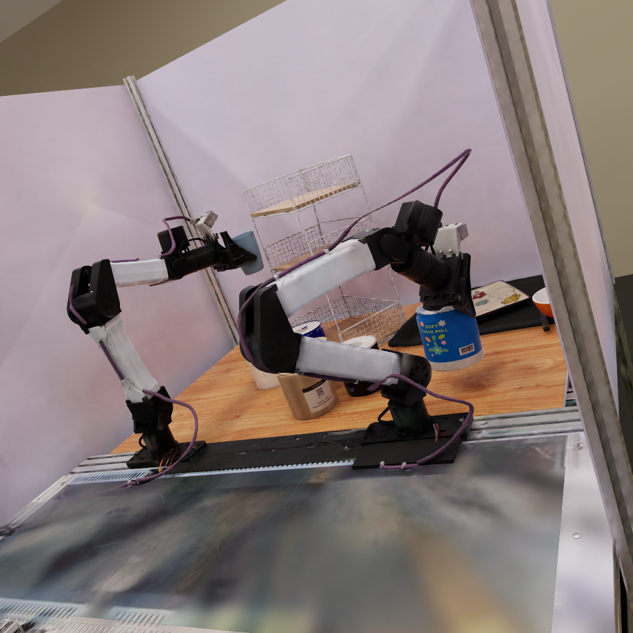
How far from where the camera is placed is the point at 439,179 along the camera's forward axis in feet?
5.472

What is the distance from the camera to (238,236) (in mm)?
1655

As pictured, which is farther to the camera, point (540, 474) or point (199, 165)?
point (199, 165)

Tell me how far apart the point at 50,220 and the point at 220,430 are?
0.734 meters

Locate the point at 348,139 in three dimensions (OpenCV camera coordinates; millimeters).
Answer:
(94, -511, 1727)

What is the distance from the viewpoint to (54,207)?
1612 millimetres

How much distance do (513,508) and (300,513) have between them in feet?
1.106

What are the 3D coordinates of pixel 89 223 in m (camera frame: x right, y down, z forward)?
(-0.646, -0.264, 1.703)

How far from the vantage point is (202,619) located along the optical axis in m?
0.803

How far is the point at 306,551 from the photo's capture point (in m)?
0.862

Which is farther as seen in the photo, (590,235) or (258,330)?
(590,235)

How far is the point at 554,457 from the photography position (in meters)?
0.864

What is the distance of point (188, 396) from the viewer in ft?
5.687

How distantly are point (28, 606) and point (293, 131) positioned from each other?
1365mm

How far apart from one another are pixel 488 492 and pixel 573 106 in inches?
41.76

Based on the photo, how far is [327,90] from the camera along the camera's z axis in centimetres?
169.7
